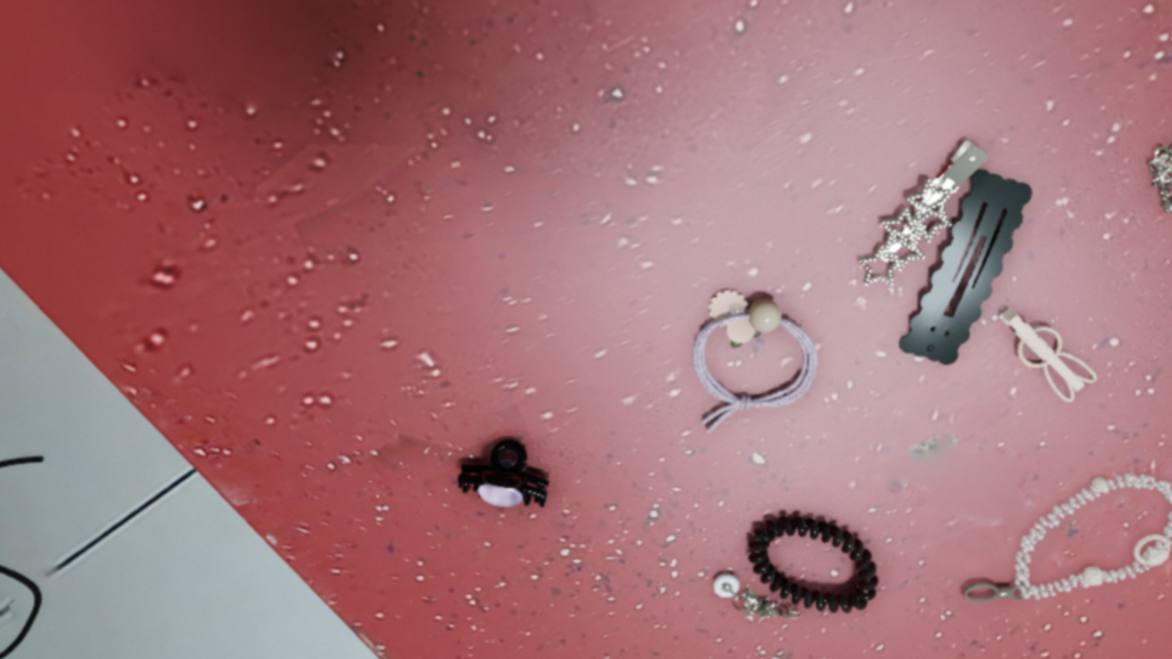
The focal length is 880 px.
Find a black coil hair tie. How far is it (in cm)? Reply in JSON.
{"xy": [759, 567], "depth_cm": 42.3}
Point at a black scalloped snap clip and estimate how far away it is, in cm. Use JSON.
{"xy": [958, 326], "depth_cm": 38.8}
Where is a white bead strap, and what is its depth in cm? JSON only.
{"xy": [1155, 557], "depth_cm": 42.4}
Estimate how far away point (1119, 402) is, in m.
0.41
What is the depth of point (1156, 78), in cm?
35.9
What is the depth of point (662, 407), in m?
0.41
